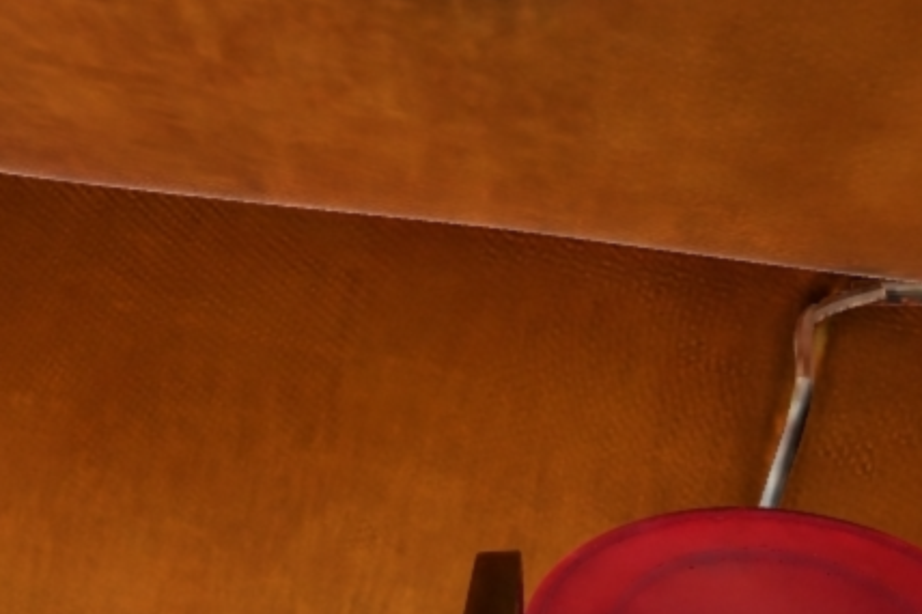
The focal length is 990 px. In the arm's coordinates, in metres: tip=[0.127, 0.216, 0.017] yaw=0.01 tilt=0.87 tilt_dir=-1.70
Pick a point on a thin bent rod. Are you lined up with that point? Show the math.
Thin bent rod: at (845, 300)
Going straight down, the gripper lands at: (789, 110)
Gap right in the picture: about 0.029 m
Gap up in the picture: about -0.075 m
Picture right, in the arm's axes = (cos(yaw), sin(yaw)) = (cos(0.01), sin(0.01)) = (1.000, 0.010)
Picture up, in the arm's axes = (-sin(yaw), cos(yaw)) = (-0.010, 1.000)
Move = gap right * picture right + gap up * picture up = 0.029 * (1.000, 0.010) + (-0.075) * (-0.010, 1.000) = (0.030, -0.075) m
New position = tip + move = (0.127, 0.216) + (0.030, -0.075) = (0.157, 0.141) m
Length of the move = sqrt(0.030^2 + (-0.075)^2) = 0.081 m
Lined up (within 0.02 m)? 0.081 >= 0.02, so no
